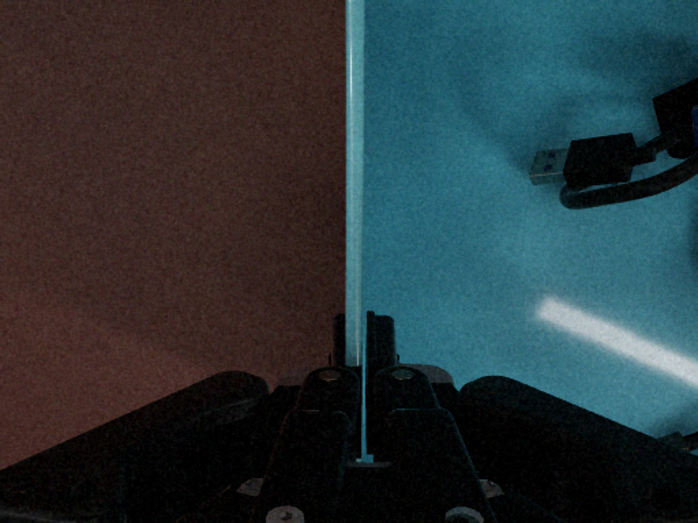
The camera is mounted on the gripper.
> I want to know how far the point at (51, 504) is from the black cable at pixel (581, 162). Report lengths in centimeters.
Around 19 centimeters.
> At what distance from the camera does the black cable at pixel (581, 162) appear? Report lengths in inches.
Close to 10 inches.
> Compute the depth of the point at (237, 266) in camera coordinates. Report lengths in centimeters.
Depth: 35 centimeters.
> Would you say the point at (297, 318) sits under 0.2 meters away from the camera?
No.
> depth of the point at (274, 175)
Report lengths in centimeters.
Roughly 34 centimeters.
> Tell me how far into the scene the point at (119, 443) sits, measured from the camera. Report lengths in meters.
That's 0.14 meters.
